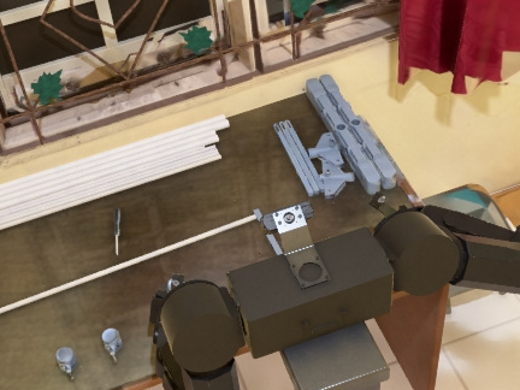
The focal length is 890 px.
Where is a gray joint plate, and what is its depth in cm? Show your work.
Location: (337, 176)
Opposite edges: (320, 179), (353, 179)
Size in the image = 353 − 320 = 33 px
Real size ≈ 8.6 cm
Distance = focal length × real size / size in the image = 890 × 8.6 / 33 = 231.9 cm
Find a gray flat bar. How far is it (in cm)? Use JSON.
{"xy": [313, 185], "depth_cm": 228.2}
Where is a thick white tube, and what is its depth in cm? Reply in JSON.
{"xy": [46, 179], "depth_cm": 239.5}
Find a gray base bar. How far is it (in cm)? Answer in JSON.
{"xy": [368, 173], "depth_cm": 224.8}
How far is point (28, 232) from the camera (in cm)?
229.7
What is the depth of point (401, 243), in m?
1.51
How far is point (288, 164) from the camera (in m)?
2.37
